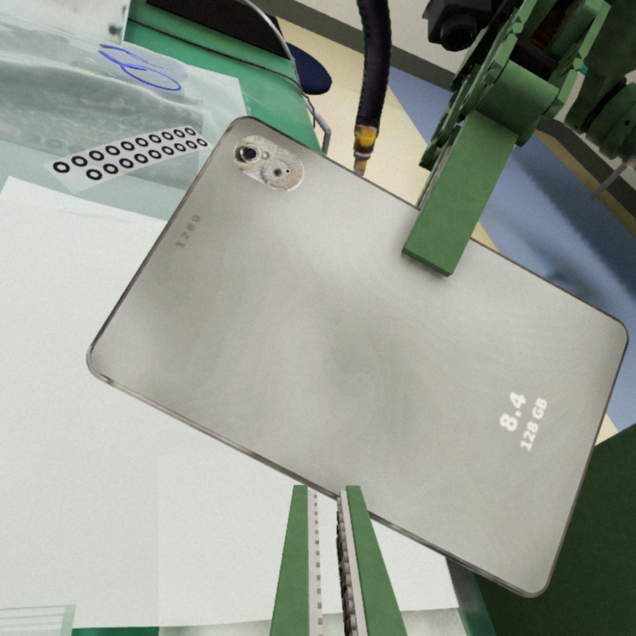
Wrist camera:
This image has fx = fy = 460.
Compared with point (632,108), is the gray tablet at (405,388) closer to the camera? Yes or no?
Yes.
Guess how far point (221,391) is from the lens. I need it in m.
0.175
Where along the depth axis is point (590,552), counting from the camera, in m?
0.392
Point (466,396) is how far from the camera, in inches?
7.6
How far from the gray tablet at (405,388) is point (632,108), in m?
0.507
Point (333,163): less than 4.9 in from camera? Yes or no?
No.
